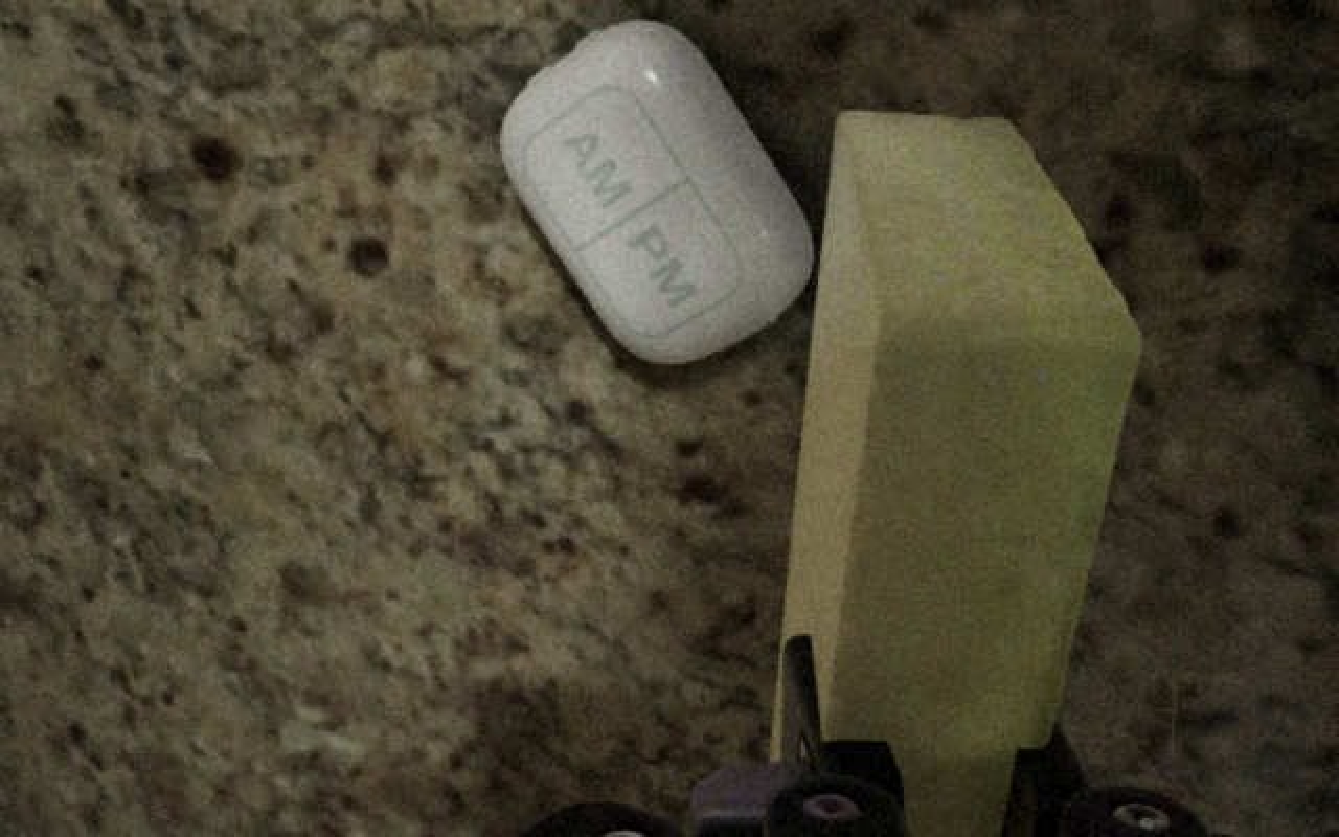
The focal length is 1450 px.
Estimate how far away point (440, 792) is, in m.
0.378
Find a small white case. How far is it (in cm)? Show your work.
Location: (733, 260)
Endpoints: (565, 56), (751, 335)
Apparent span = sqrt((751 - 565)**2 + (335 - 56)**2) = 335 px
True span ~ 5.9 cm
Distance from the camera = focal length * true span / apparent span = 1450 * 5.9 / 335 = 25.5 cm
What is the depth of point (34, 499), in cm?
39.5
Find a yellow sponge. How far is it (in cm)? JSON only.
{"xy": [984, 509], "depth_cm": 12.8}
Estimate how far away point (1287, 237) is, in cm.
23.6
